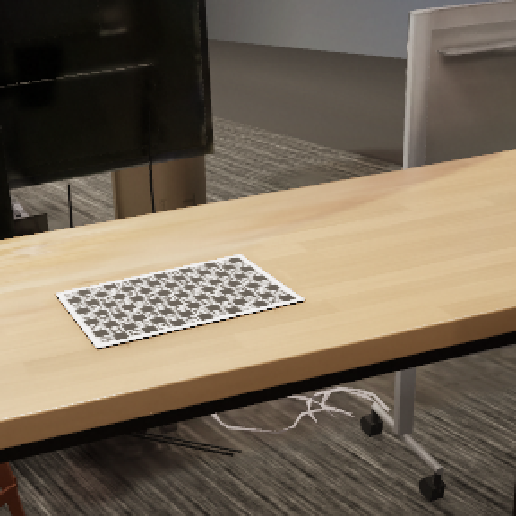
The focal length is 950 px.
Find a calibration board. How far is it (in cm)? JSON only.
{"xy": [217, 294], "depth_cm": 132.9}
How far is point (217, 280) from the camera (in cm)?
137.7
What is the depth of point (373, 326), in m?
1.203
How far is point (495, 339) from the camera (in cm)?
128.4
